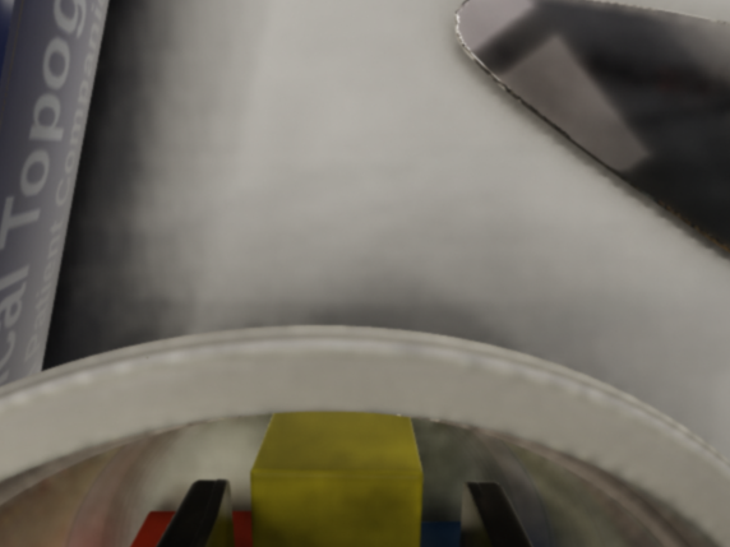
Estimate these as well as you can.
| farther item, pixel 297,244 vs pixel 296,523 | pixel 297,244 |
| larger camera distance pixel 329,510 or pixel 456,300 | pixel 456,300 |
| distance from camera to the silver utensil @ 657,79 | 98mm |
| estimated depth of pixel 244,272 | 104mm |
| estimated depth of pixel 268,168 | 100mm |
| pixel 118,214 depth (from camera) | 100mm |
